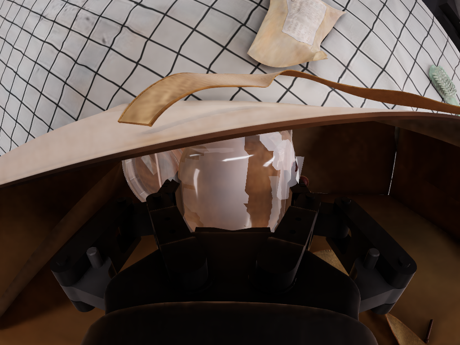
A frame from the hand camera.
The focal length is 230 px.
Operator: Determine the left-right offset of the green brush from the fingertips. Reply in plain English.
Robot: The lateral shift required before the jaws line up with the green brush is 32.7 centimeters right.
Operator: Give the vertical distance between the gripper's pointing direction and the green brush in the hand-mounted camera view. Reply in plain English.
Robot: On the wrist cam picture, the green brush is away from where the fingers aim, vertically, by 13.1 centimeters up.
Operator: Estimate how much forward motion is left before the fingertips draw level with the green brush. Reply in plain English.
Robot: The approach depth from the fingertips to the green brush is about 13.7 centimeters.
